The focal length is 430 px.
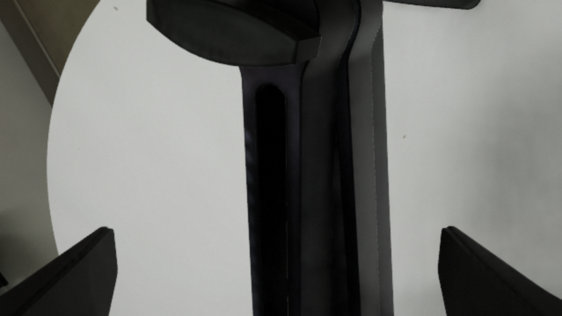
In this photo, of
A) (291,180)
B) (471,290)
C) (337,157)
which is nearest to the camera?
(471,290)

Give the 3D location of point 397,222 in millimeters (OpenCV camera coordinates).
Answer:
(102, 56, 375)

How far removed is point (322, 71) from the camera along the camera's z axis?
113 mm

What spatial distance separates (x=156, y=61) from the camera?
0.446 metres

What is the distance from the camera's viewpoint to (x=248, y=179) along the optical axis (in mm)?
121

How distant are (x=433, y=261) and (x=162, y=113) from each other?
31.1 cm

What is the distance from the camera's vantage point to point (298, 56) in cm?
7.9

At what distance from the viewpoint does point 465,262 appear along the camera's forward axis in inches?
3.33

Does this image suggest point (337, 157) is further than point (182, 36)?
Yes

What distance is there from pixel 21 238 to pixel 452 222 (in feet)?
4.621

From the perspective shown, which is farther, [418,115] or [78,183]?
[78,183]

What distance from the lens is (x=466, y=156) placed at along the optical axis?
32.9 cm

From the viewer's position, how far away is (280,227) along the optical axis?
136mm

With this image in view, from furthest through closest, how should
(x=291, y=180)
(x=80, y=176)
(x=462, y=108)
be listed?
(x=80, y=176) > (x=462, y=108) > (x=291, y=180)

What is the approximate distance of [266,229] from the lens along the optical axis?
128 millimetres

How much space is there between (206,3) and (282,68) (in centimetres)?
2.7

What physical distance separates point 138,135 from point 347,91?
16.35 inches

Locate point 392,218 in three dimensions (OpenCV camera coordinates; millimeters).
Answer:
(98, 53, 376)

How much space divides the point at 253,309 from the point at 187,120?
339 mm

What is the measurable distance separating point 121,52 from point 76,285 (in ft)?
1.415

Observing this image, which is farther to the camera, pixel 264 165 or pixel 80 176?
pixel 80 176

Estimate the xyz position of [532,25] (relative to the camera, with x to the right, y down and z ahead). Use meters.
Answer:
(0.165, -0.087, 0.281)

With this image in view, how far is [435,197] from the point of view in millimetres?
351
